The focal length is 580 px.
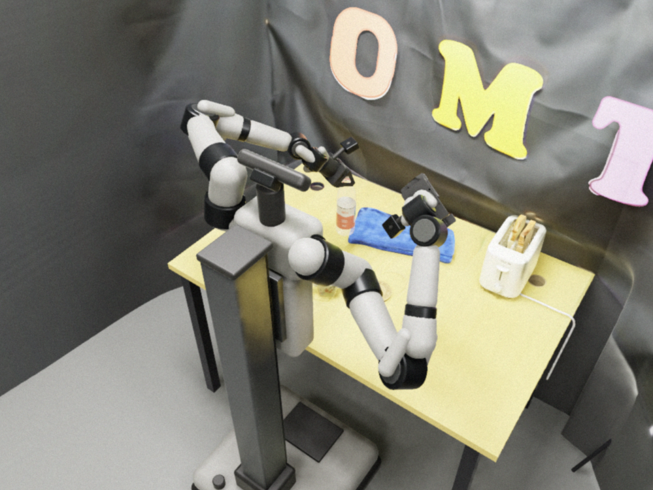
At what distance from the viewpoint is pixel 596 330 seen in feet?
6.618

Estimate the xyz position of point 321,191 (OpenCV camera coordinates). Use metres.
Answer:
(-0.018, -0.208, 2.240)

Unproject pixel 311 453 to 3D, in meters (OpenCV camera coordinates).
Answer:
(-0.051, 0.710, 1.977)

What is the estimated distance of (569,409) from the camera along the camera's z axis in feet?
7.571

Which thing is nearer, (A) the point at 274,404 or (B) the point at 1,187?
(A) the point at 274,404

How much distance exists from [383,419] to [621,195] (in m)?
1.250

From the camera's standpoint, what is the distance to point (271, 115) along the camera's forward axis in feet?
7.994

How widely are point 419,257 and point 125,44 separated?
149.1 cm

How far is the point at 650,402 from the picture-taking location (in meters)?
1.711

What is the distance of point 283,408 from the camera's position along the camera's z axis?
6.943 ft

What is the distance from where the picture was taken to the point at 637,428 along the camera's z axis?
1813 mm

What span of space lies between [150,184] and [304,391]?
3.589ft

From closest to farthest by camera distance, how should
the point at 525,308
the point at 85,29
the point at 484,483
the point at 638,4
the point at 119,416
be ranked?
the point at 638,4 < the point at 525,308 < the point at 85,29 < the point at 484,483 < the point at 119,416

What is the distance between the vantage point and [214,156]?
4.273 feet

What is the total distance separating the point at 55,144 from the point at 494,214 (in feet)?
5.180

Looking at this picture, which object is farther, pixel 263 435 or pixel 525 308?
pixel 525 308

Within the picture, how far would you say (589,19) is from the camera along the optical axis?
4.778ft

